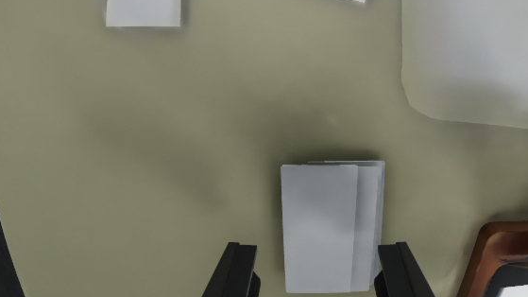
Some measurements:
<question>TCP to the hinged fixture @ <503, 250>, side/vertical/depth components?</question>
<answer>4.1in to the right, 0.7in down and 0.9in forward.</answer>
